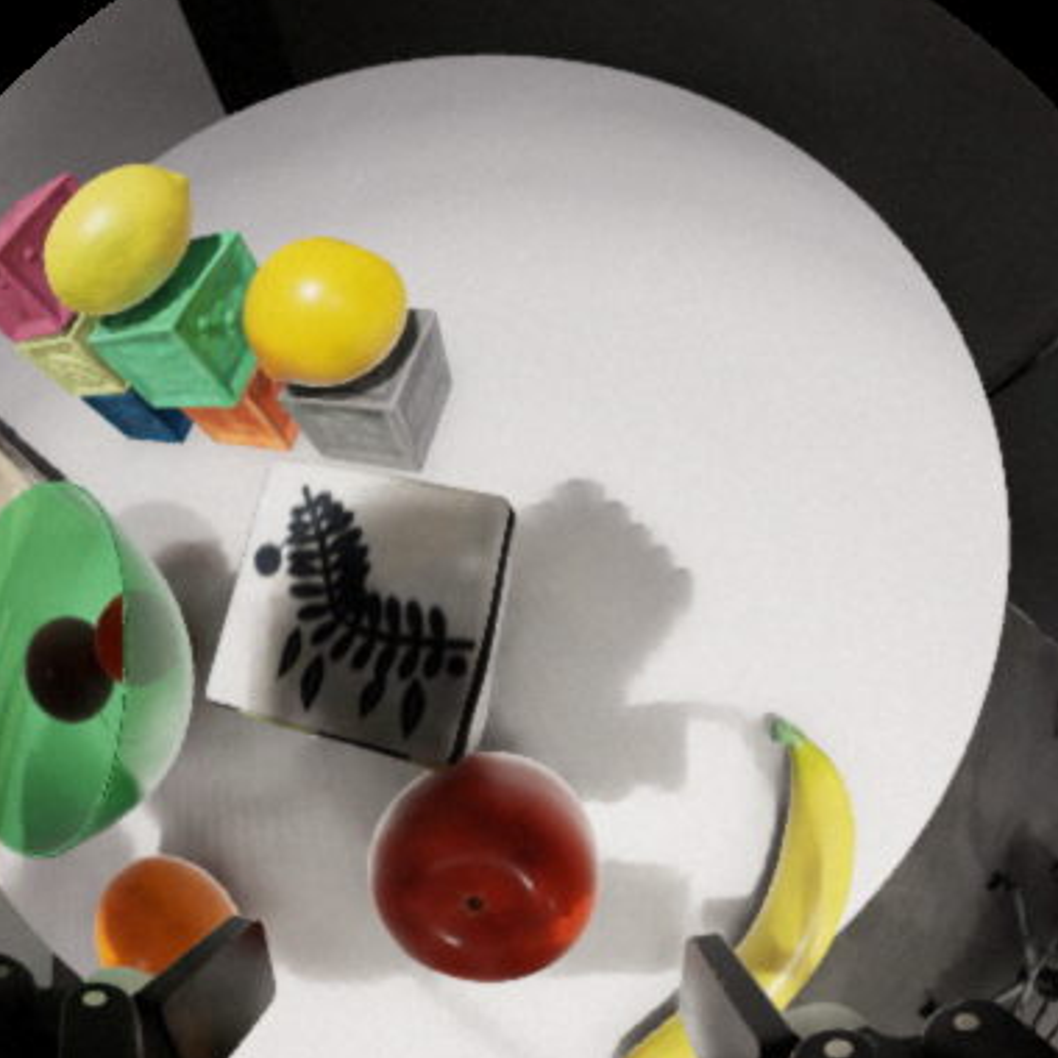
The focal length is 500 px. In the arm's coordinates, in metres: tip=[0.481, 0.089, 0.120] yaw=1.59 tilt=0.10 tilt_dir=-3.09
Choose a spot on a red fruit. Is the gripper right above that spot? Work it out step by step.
Red fruit: pixel (502, 870)
Going straight down, the gripper lands at: (486, 903)
Gap right in the picture ≈ 0.004 m
Gap up in the picture ≈ 0.012 m
Picture right, in the arm's axes = (cos(yaw), sin(yaw)) = (cos(1.59), sin(1.59)) = (-0.019, 1.000)
Picture up, in the arm's axes = (-sin(yaw), cos(yaw)) = (-1.000, -0.019)
Move = gap right · picture right + gap up · picture up = 0.004 · (-0.019, 1.000) + 0.012 · (-1.000, -0.019) = (-0.012, 0.004) m
Target = tip + move = (0.481, 0.089) + (-0.012, 0.004) = (0.469, 0.093) m
Distance to move = √((-0.012)² + 0.004²) = 0.013 m
Lined up (within 0.02 m)? 0.013 < 0.02, so yes
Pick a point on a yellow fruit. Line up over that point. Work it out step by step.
Yellow fruit: pixel (332, 332)
Going straight down, the gripper lands at: (486, 903)
Gap right in the picture ≈ -0.051 m
Gap up in the picture ≈ 0.167 m
Picture right, in the arm's axes = (cos(yaw), sin(yaw)) = (cos(1.59), sin(1.59)) = (-0.019, 1.000)
Picture up, in the arm's axes = (-sin(yaw), cos(yaw)) = (-1.000, -0.019)
Move = gap right · picture right + gap up · picture up = -0.051 · (-0.019, 1.000) + 0.167 · (-1.000, -0.019) = (-0.166, -0.054) m
Target = tip + move = (0.481, 0.089) + (-0.166, -0.054) = (0.315, 0.035) m
Distance to move = √((-0.166)² + (-0.054)²) = 0.175 m
Lined up before moving (within 0.02 m)? 0.175 ≥ 0.02, so no
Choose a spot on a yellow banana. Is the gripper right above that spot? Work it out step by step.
Yellow banana: pixel (814, 870)
Going straight down, the gripper lands at: (486, 903)
Gap right in the picture ≈ 0.124 m
Gap up in the picture ≈ -0.014 m, after correcting for the viewing angle (in raw pixels, the point is above the landing spot)
Picture right, in the arm's axes = (cos(yaw), sin(yaw)) = (cos(1.59), sin(1.59)) = (-0.019, 1.000)
Picture up, in the arm's axes = (-sin(yaw), cos(yaw)) = (-1.000, -0.019)
Move = gap right · picture right + gap up · picture up = 0.124 · (-0.019, 1.000) + (-0.014) · (-1.000, -0.019) = (0.012, 0.124) m
Target = tip + move = (0.481, 0.089) + (0.012, 0.124) = (0.493, 0.213) m
Distance to move = √(0.012² + 0.124²) = 0.125 m
Lined up (within 0.02 m)? 0.125 ≥ 0.02, so no
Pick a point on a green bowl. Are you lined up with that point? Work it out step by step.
Green bowl: pixel (32, 794)
Going straight down, the gripper lands at: (486, 903)
Gap right in the picture ≈ -0.218 m
Gap up in the picture ≈ -0.003 m
Picture right, in the arm's axes = (cos(yaw), sin(yaw)) = (cos(1.59), sin(1.59)) = (-0.019, 1.000)
Picture up, in the arm's axes = (-sin(yaw), cos(yaw)) = (-1.000, -0.019)
Move = gap right · picture right + gap up · picture up = -0.218 · (-0.019, 1.000) + (-0.003) · (-1.000, -0.019) = (0.007, -0.218) m
Target = tip + move = (0.481, 0.089) + (0.007, -0.218) = (0.488, -0.129) m
Distance to move = √(0.007² + (-0.218)²) = 0.218 m
Lined up (within 0.02 m)? 0.218 ≥ 0.02, so no
